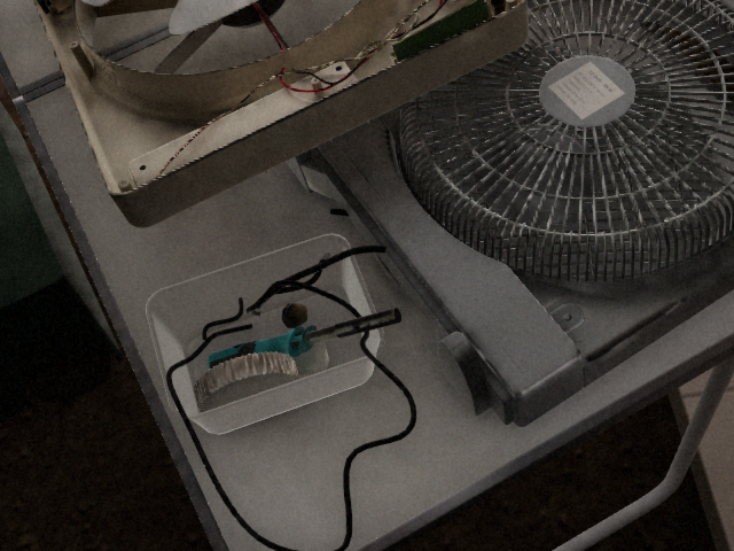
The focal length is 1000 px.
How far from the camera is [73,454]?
62.19 inches

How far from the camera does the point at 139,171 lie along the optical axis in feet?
2.690

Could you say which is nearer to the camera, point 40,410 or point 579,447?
point 579,447

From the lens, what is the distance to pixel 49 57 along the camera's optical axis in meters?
1.066

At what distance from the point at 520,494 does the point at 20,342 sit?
2.485 ft

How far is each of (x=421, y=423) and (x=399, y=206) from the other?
180mm

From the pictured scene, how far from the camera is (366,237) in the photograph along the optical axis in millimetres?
862

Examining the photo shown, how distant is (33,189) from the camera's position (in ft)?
5.035

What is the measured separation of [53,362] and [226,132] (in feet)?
2.619

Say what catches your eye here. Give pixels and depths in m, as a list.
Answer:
- teal soldering iron (304, 338): 0.802 m
- black cord (336, 257): 0.813 m

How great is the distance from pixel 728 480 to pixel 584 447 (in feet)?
0.690

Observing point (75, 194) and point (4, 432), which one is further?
point (4, 432)

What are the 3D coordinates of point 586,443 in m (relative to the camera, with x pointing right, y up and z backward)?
(0.332, -0.254, -1.510)

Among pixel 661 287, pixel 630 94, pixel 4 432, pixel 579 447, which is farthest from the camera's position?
pixel 4 432

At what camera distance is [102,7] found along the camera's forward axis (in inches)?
39.81

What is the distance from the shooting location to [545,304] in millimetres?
785

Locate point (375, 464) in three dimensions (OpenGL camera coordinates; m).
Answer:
(0.007, -0.151, -0.800)

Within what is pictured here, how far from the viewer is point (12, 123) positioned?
1752 mm
